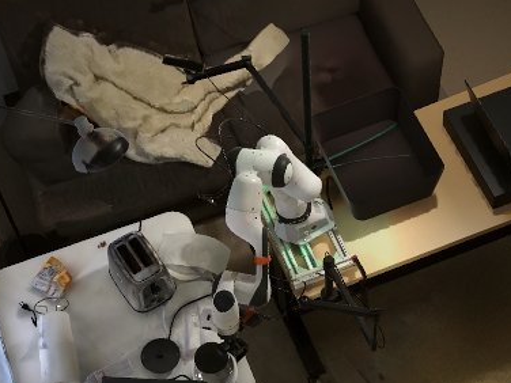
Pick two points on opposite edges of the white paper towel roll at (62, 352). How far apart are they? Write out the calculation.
Physical size: about 12.9 cm
Opposite edges: (39, 356), (75, 351)
Size in the image = sqrt((75 - 39)^2 + (356 - 351)^2) = 36 px
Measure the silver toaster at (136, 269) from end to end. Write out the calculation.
Physical size: about 28.6 cm
Opposite edges: (118, 238), (158, 305)
Size in the image = sqrt((158 - 118)^2 + (305 - 238)^2) = 78 px
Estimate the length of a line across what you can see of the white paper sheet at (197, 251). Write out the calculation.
Physical size: about 26.5 cm
Opposite edges: (160, 244), (229, 258)
Size in the image = sqrt((229 - 160)^2 + (258 - 244)^2) = 70 px
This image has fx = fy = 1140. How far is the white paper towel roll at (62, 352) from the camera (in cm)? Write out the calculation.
Depth = focal length * physical size / size in the image = 1140 * 12.9 / 36 = 408.5 cm
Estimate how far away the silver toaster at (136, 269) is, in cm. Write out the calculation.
Depth = focal length * physical size / size in the image = 1140 * 28.6 / 78 = 418.0 cm
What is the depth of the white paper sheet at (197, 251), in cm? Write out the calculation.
Depth = focal length * physical size / size in the image = 1140 * 26.5 / 70 = 431.6 cm
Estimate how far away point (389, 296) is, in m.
4.976
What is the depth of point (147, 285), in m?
4.044
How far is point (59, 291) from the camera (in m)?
4.216
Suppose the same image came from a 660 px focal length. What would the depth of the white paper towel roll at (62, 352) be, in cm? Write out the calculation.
Depth = focal length * physical size / size in the image = 660 * 12.9 / 36 = 236.5 cm
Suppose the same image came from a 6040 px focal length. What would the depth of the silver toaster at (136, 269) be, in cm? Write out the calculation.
Depth = focal length * physical size / size in the image = 6040 * 28.6 / 78 = 2214.7 cm
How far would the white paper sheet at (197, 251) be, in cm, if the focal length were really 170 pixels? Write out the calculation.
Depth = focal length * physical size / size in the image = 170 * 26.5 / 70 = 64.4 cm
